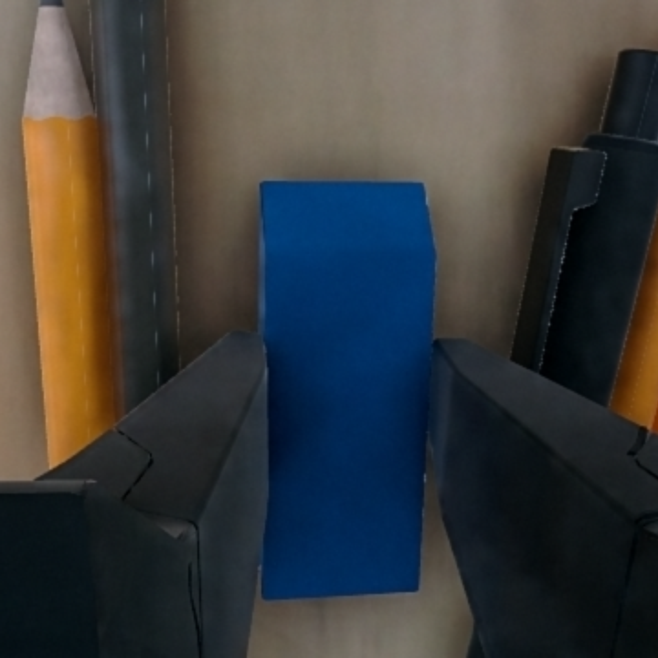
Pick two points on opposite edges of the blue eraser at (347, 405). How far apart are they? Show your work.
Real size ≈ 4.9 cm
Edges: (347, 181), (347, 595)
Size in pixels = 595 − 181 = 414 px
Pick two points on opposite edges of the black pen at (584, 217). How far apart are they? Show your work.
Real size ≈ 1.3 cm
Edges: (539, 206), (652, 234)
Size in pixels = √((652 − 539)² + (234 − 206)²) = 116 px
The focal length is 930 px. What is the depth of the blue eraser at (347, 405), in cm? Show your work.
Distance = focal length × real size / size in pixels = 930 × 4.9 / 414 = 11.0 cm
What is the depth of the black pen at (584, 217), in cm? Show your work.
Distance = focal length × real size / size in pixels = 930 × 1.3 / 116 = 10.4 cm
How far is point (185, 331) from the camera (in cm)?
11.2
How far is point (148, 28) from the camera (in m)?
0.096
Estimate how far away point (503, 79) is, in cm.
11.0
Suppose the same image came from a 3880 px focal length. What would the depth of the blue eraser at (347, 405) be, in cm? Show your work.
Distance = focal length × real size / size in pixels = 3880 × 4.9 / 414 = 45.9 cm
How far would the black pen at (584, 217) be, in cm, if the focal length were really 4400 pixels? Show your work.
Distance = focal length × real size / size in pixels = 4400 × 1.3 / 116 = 49.3 cm
